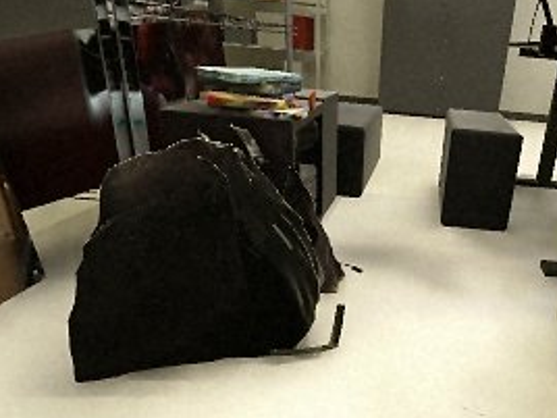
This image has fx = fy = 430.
more distant: the spot at (x=510, y=394) or the spot at (x=470, y=181) = the spot at (x=470, y=181)
distance camera to the backpack seen at (x=173, y=233) = 90 cm
more distant of the folded cloths seen at (x=267, y=86) / the spot at (x=177, y=323) = the folded cloths seen at (x=267, y=86)
camera-to-spot at (x=204, y=260) distance = 89 cm
camera range gap the spot at (x=335, y=202) over the spot at (x=377, y=258) = 50 cm
the folded cloths seen at (x=267, y=86) / the spot at (x=406, y=369) distance = 75 cm
line length the spot at (x=335, y=202) to the backpack seen at (x=173, y=233) = 105 cm
depth reading for the spot at (x=406, y=369) = 87 cm
